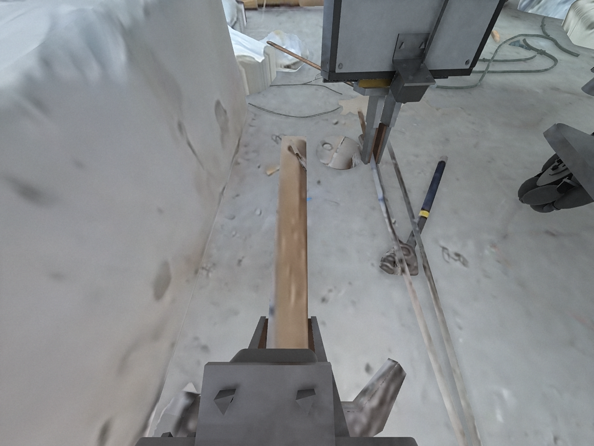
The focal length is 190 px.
farther one between the long thin rods located at (x=470, y=421) and the rope located at (x=555, y=41) ... the rope
the round disc located at (x=338, y=157) distance from viewpoint ... 32.2 cm
lens-to-point (x=353, y=147) distance ... 33.4 cm
point (x=412, y=268) range from camera ... 21.9 cm
point (x=294, y=329) camera depth ... 12.5 cm
depth to point (x=289, y=52) ... 40.1 cm
lens-to-point (x=187, y=425) distance ... 10.2 cm
closer to camera (point (x=300, y=318) vs point (x=386, y=84)) ... point (x=300, y=318)
